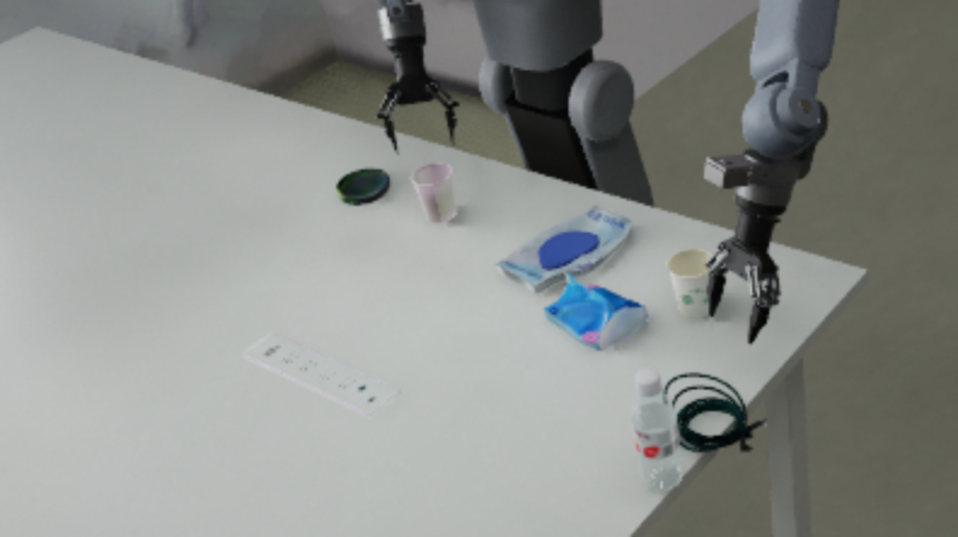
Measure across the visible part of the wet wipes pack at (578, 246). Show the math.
True span: about 22.7 cm
Edges: (510, 280), (631, 220)
Span in pixels = sqrt((631 - 510)^2 + (280 - 220)^2) = 135 px
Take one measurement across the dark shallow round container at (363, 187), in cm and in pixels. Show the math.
True span: about 10.0 cm
Edges: (336, 187), (389, 187)
Span in pixels = 389 - 336 = 53 px
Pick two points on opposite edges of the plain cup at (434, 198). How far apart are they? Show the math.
True span: about 10.3 cm
Edges: (430, 164), (437, 221)
Span in pixels = sqrt((437 - 430)^2 + (221 - 164)^2) = 57 px
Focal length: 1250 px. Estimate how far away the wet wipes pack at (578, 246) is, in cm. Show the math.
Depth = focal length * true span / span in pixels = 1250 * 22.7 / 135 = 210.2 cm
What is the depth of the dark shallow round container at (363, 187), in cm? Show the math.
Depth = focal length * true span / span in pixels = 1250 * 10.0 / 53 = 235.8 cm
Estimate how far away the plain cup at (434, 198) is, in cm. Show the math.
Depth = focal length * true span / span in pixels = 1250 * 10.3 / 57 = 225.9 cm
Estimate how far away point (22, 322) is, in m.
2.111
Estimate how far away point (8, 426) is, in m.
1.889
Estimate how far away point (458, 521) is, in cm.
161.5
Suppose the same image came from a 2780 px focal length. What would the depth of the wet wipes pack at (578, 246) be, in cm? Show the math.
Depth = focal length * true span / span in pixels = 2780 * 22.7 / 135 = 467.5 cm
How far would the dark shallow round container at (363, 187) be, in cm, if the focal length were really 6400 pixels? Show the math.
Depth = focal length * true span / span in pixels = 6400 * 10.0 / 53 = 1207.5 cm
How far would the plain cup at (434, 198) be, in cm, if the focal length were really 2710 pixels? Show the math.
Depth = focal length * true span / span in pixels = 2710 * 10.3 / 57 = 489.7 cm
